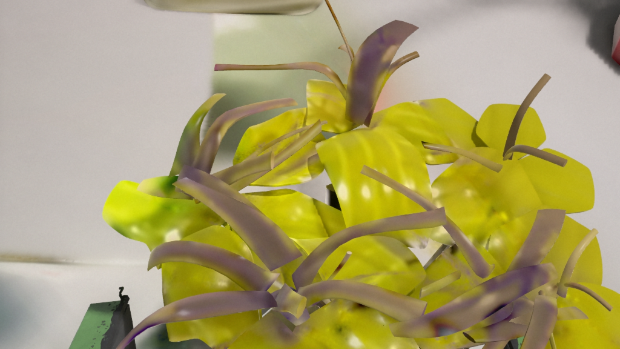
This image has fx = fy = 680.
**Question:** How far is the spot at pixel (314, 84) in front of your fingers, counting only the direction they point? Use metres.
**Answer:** Around 0.007 m to go.

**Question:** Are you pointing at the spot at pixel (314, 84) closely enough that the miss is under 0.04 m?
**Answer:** no

